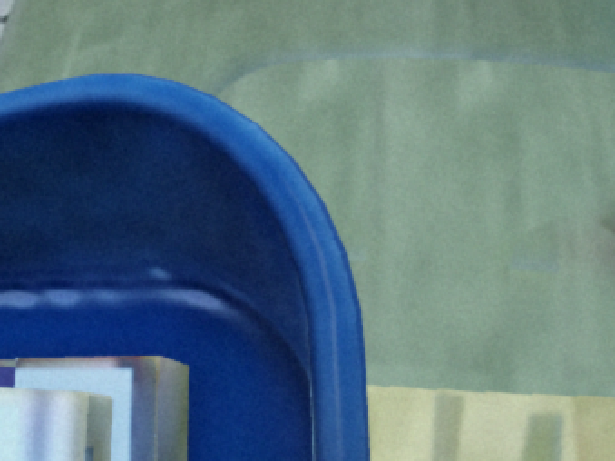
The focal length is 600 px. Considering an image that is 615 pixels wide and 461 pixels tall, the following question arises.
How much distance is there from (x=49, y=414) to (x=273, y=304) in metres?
0.049

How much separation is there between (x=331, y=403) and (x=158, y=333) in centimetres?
8.1

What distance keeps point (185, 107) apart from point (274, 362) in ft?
0.214

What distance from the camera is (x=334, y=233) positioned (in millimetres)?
74

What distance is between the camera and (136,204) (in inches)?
4.38

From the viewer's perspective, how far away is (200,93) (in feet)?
0.274

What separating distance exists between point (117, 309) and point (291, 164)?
0.082 metres

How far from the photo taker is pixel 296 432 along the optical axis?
4.80 inches

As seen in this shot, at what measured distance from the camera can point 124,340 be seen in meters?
0.138

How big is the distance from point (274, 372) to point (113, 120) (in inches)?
2.56

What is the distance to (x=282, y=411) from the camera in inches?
4.89

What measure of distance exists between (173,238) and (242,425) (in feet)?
0.141

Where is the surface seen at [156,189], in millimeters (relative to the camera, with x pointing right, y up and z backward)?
(-27, 8, -105)

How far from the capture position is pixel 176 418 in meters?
0.122

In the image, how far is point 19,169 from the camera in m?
0.104

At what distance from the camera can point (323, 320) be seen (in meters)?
0.068

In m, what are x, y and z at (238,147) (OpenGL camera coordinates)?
(-0.009, 0.011, -0.078)

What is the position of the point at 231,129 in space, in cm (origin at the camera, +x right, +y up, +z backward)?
(-1.0, 1.4, -7.9)
